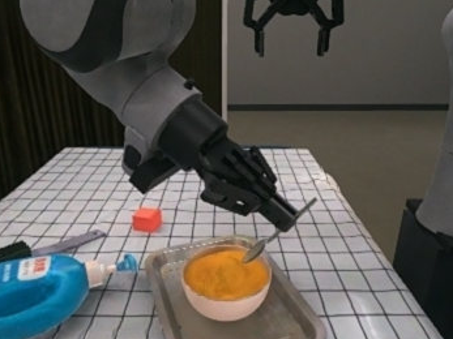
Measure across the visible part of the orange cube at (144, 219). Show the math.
True span: about 5.3 cm
Opposite edges: (131, 218), (161, 221)
Span in pixels = sqrt((161 - 131)^2 + (221 - 218)^2) = 30 px
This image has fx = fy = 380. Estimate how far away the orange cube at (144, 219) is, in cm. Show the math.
Distance = focal length * true span / span in pixels = 380 * 5.3 / 30 = 67.1 cm
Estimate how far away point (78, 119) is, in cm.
114.0
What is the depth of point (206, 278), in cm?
49.8
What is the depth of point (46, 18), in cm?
30.0
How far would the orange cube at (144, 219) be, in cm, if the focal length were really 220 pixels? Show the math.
Distance = focal length * true span / span in pixels = 220 * 5.3 / 30 = 38.9 cm
